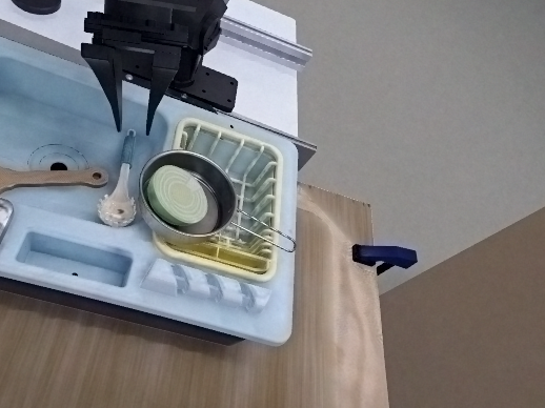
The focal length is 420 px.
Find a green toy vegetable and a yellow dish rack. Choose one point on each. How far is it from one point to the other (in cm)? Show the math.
Green toy vegetable: pixel (173, 204), depth ≈ 38.6 cm
Yellow dish rack: pixel (212, 260), depth ≈ 41.8 cm
Offset in the image plane ≈ 6.4 cm
Depth offset = 41.8 − 38.6 = 3.2 cm
Total distance = √(offset in the image plane² + depth offset²) = √(6.4² + 3.2²) = 7.2 cm
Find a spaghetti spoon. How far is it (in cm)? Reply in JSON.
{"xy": [119, 200], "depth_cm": 44.4}
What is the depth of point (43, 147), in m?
0.49
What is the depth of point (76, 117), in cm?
51.7
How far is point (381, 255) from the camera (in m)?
0.58
